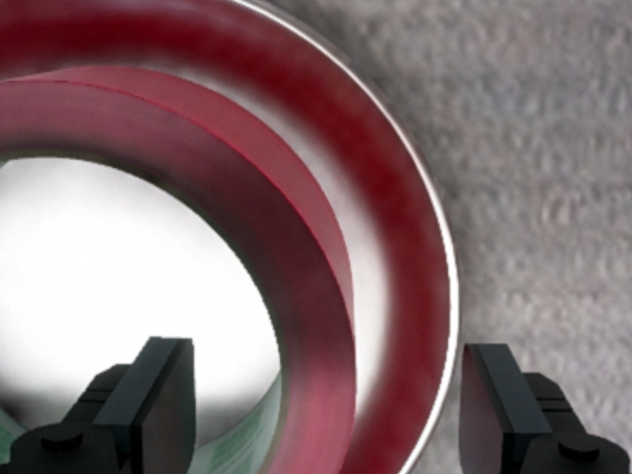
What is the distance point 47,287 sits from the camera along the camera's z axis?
0.668ft

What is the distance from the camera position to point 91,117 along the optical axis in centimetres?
14.8

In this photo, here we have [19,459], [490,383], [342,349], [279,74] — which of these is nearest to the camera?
[19,459]

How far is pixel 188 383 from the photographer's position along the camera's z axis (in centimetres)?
15.2

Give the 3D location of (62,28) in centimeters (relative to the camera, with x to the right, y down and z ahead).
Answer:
(-5.1, -4.2, 18.7)

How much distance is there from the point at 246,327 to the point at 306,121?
48mm

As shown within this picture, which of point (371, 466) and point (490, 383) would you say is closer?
point (490, 383)

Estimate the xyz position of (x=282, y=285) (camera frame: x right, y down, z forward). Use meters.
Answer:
(-0.006, 0.008, 0.153)

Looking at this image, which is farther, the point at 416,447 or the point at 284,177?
the point at 416,447

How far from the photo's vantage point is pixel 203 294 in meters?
0.203

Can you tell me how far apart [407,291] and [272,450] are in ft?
0.169

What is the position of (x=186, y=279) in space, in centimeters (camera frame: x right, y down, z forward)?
(-2.8, 0.9, 20.2)

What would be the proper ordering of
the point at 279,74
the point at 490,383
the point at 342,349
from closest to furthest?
the point at 490,383 → the point at 342,349 → the point at 279,74

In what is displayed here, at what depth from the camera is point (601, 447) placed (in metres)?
0.112

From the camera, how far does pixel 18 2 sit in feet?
0.591

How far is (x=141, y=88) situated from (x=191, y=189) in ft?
0.069

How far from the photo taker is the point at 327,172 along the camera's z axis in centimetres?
19.5

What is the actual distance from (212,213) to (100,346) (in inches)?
2.72

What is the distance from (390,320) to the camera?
20.0 cm

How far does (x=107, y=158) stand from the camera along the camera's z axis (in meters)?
0.150

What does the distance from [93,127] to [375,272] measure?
74 millimetres

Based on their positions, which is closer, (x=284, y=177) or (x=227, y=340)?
(x=284, y=177)

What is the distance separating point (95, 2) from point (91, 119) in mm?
44
